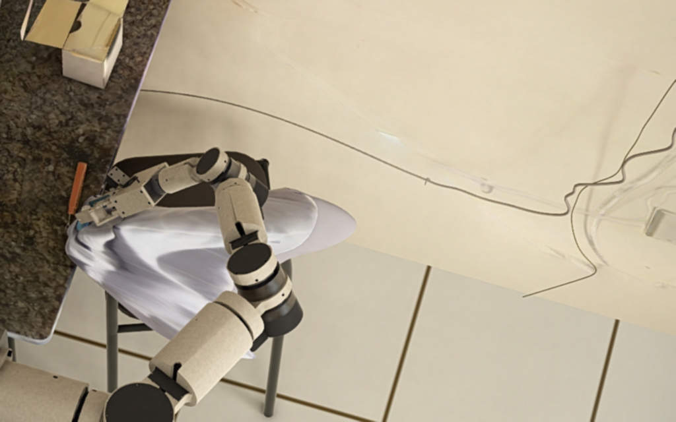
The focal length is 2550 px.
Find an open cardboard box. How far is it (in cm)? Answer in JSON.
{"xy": [75, 26], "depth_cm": 454.9}
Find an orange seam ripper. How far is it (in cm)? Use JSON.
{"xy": [82, 165], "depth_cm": 449.8}
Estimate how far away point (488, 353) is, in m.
5.344
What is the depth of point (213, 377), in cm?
391.0
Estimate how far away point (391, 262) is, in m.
5.420
